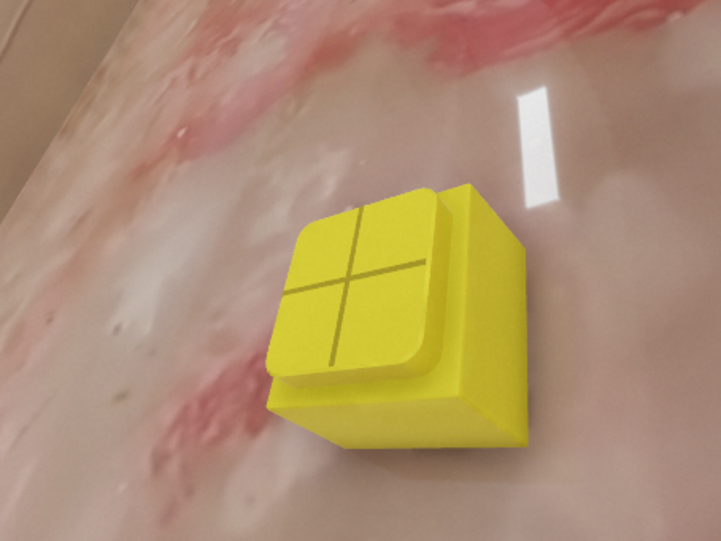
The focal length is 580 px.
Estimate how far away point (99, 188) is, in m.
0.253
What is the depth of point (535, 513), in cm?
7.2
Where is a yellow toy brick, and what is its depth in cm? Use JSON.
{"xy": [393, 310], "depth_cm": 7.3}
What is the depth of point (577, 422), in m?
0.075
